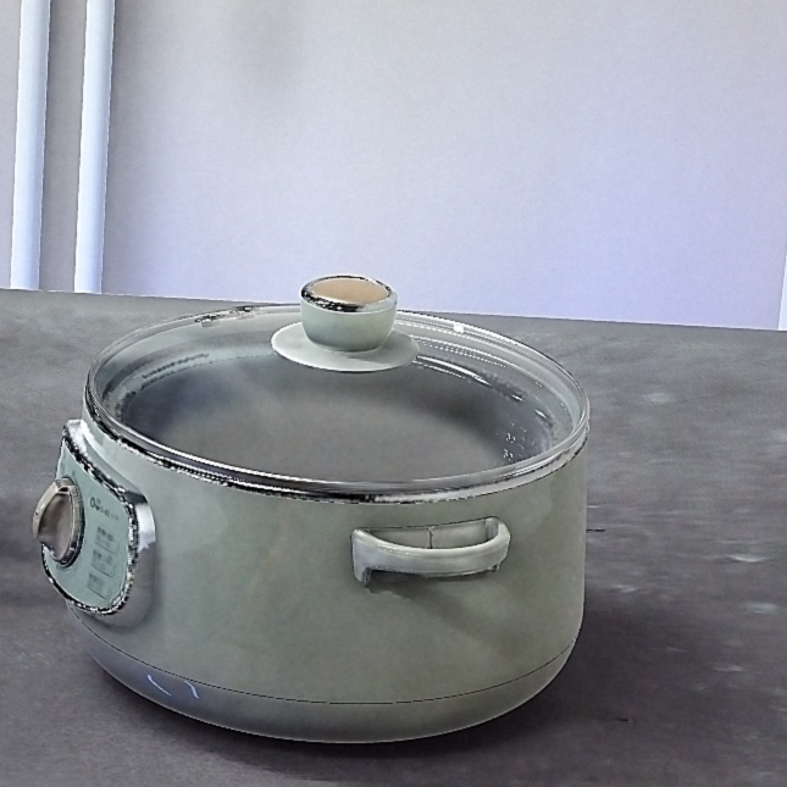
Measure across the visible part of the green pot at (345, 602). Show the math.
True size: about 25.3 cm
Opposite edges: (41, 548), (584, 594)
Apparent size = sqrt((584 - 41)^2 + (594 - 548)^2) = 545 px
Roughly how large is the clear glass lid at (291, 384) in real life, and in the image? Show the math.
True size: about 23.5 cm
Opposite edges: (86, 384), (580, 384)
Apparent size = 580 - 86 = 494 px
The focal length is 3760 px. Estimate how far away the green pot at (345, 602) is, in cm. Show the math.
Distance = focal length * true size / apparent size = 3760 * 25.3 / 545 = 174.5 cm
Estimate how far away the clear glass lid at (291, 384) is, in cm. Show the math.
Distance = focal length * true size / apparent size = 3760 * 23.5 / 494 = 178.9 cm
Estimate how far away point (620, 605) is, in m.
1.91
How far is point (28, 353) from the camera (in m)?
2.19
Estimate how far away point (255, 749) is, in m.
1.72
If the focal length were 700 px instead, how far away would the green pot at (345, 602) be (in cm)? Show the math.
Distance = focal length * true size / apparent size = 700 * 25.3 / 545 = 32.5 cm
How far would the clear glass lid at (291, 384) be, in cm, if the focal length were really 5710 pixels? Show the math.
Distance = focal length * true size / apparent size = 5710 * 23.5 / 494 = 271.6 cm
